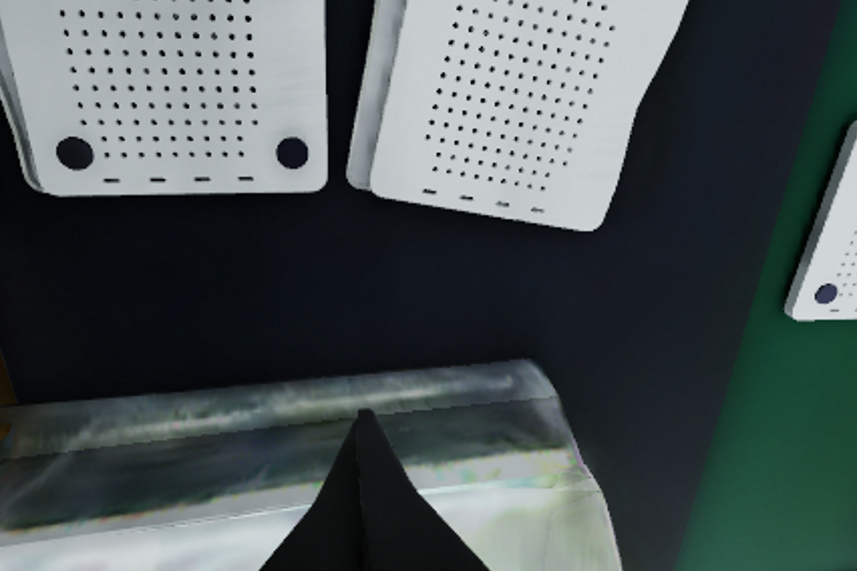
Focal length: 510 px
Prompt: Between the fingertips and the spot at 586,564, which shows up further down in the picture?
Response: The spot at 586,564.

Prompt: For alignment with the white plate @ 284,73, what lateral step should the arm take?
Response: Left by 1.0in.

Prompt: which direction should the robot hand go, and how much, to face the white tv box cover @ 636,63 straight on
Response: Right by 4.1in, up by 2.8in.

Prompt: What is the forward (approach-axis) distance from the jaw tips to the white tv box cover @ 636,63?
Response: 4.4in.

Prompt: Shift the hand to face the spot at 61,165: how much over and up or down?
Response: Left by 4.1in, up by 1.5in.

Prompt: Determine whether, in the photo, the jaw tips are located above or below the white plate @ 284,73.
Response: Below.

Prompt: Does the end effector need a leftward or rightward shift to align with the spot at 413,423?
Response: Right.

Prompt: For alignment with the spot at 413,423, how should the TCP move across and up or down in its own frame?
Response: Right by 0.8in, down by 3.1in.

